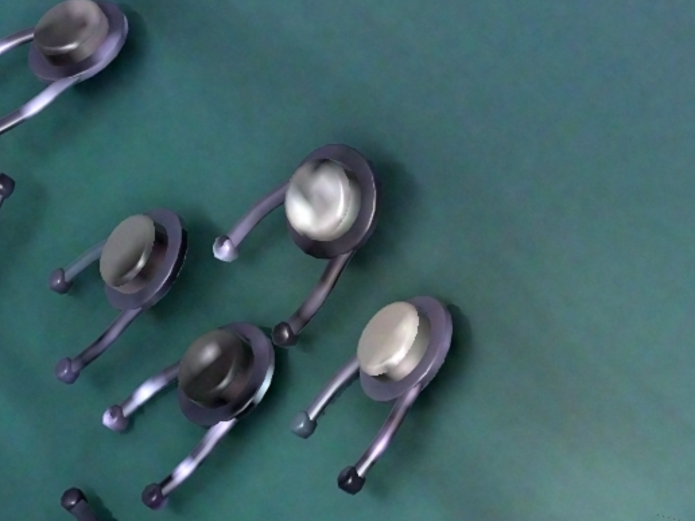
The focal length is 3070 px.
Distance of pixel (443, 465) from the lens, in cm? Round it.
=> 43cm.
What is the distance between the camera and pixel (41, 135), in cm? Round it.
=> 49cm.
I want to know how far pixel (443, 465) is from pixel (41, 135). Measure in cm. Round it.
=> 10cm.
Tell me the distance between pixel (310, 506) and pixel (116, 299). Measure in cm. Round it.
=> 4cm.
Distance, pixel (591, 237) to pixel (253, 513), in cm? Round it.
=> 6cm.
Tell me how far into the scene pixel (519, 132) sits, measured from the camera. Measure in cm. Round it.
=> 44cm.
